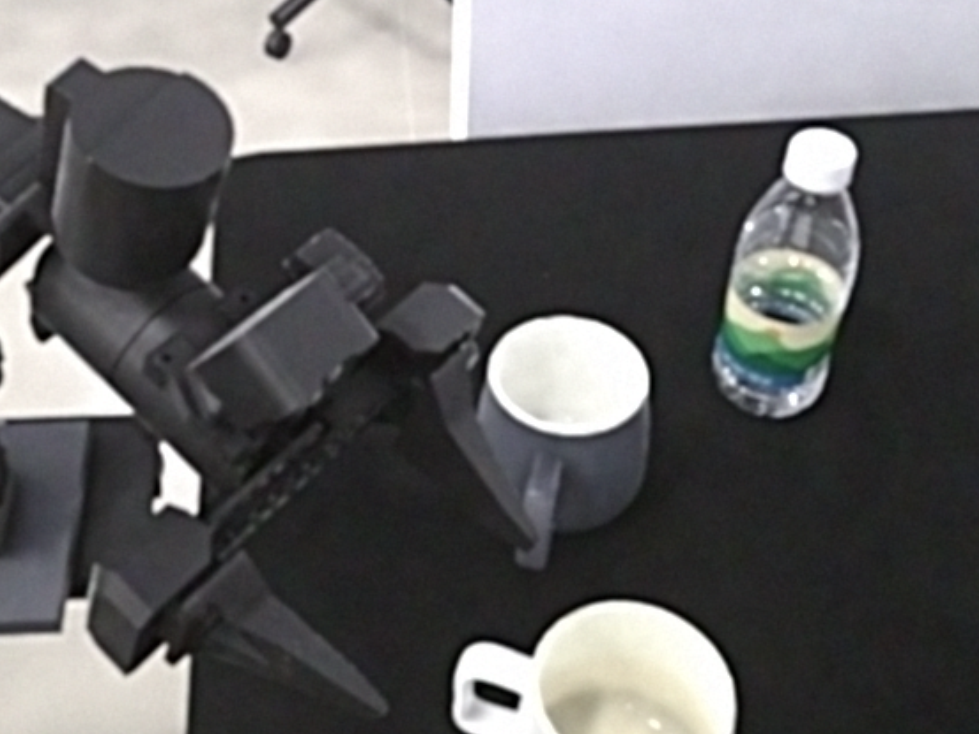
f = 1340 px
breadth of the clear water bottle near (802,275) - 60 mm
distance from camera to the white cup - 640 mm
